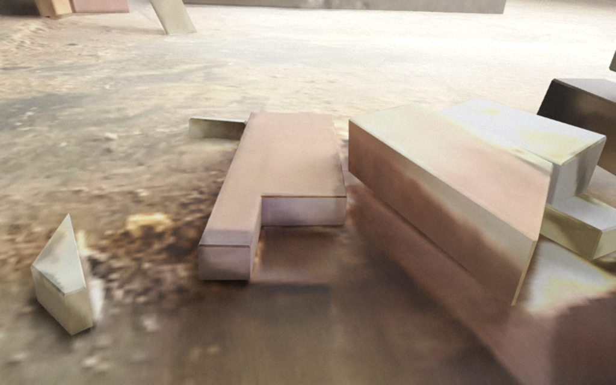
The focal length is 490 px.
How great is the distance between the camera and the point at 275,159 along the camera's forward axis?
40.6cm

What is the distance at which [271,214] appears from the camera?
13.97 inches

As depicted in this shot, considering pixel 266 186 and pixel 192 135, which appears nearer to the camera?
pixel 266 186

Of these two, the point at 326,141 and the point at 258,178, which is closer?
the point at 258,178

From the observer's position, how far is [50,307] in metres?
0.27

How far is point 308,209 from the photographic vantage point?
356 millimetres

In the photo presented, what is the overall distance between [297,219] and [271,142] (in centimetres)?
10.7

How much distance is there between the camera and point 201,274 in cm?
29.9

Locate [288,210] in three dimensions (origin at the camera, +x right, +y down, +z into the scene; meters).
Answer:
(-0.014, 0.013, 0.355)

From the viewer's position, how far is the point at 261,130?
18.24 inches

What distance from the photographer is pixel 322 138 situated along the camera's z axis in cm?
45.4

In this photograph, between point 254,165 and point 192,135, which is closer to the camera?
point 254,165

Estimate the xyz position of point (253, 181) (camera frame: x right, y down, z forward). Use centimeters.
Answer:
(-4.1, -0.8, 36.7)

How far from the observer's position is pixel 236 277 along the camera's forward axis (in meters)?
0.30

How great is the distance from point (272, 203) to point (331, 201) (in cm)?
4.3

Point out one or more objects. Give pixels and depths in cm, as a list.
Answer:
- flat offcut (281,168): 39.2 cm
- small thin rectangular block (235,130): 50.1 cm
- pointed wooden offcut (64,269): 26.5 cm

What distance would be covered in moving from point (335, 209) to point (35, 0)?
1.10 meters

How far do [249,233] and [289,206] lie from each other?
56 mm
